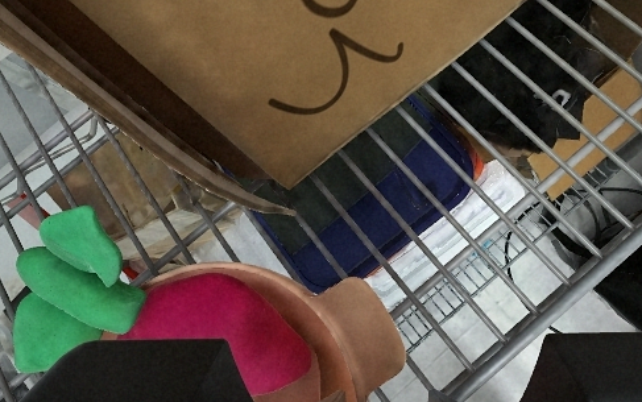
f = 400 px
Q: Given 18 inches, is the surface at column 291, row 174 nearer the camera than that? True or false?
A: true
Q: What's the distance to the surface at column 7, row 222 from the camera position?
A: 27.1 centimeters
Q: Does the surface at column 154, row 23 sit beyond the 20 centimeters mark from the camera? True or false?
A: false
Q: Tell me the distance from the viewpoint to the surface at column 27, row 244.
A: 120.7 centimeters
